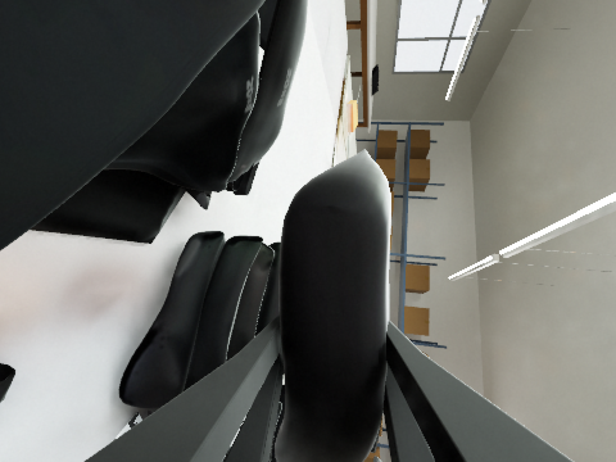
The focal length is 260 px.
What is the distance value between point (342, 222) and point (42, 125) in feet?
0.31

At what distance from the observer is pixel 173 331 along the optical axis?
0.775 ft

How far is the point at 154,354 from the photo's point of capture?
231 millimetres

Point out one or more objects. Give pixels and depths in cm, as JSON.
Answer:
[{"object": "black pouch", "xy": [348, 336], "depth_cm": 8.0}]

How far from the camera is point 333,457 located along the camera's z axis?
10.1 cm

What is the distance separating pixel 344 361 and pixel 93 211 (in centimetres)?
20.3

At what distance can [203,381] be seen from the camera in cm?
6.4

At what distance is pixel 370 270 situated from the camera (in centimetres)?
7.8

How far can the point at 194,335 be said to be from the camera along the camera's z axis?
25.1cm

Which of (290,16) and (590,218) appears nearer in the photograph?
(290,16)

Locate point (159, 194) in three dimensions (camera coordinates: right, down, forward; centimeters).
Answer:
(-12.6, -3.2, 24.8)

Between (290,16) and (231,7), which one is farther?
(290,16)

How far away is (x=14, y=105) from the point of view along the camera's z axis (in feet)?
0.27

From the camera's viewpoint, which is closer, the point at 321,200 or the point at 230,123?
the point at 321,200

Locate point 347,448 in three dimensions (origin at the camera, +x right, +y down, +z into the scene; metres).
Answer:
(0.016, 0.081, 0.095)

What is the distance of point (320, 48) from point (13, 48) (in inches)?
34.11

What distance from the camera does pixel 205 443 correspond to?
0.05 metres
